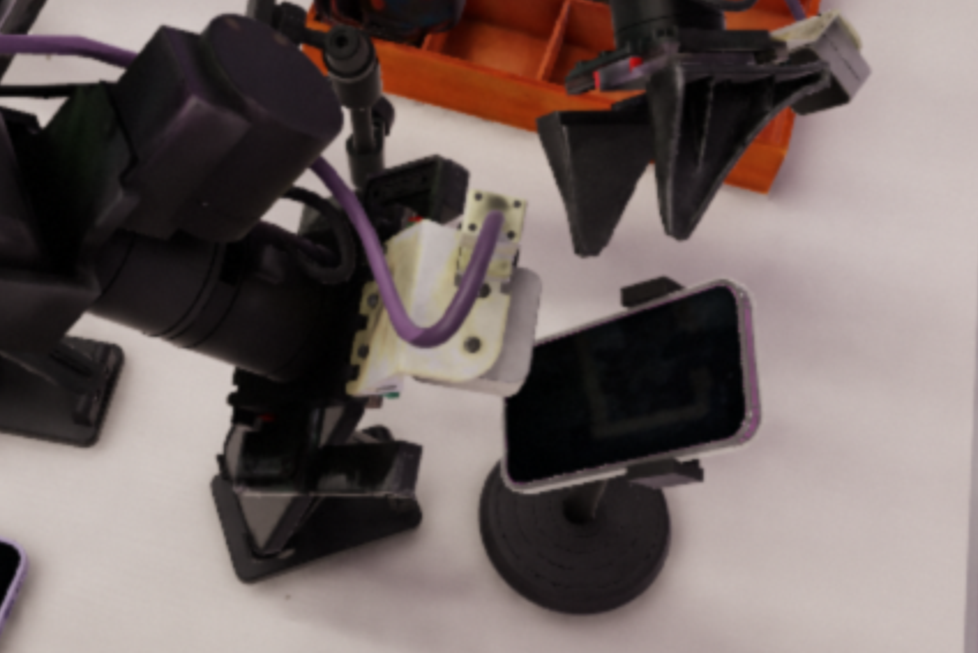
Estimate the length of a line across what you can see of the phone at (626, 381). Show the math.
True span: about 7.4 cm
Edges: (612, 313), (643, 461)
Apparent span = sqrt((643 - 612)^2 + (461 - 313)^2) = 151 px
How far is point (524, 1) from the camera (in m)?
0.943
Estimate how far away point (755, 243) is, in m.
0.880
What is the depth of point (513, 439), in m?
0.643
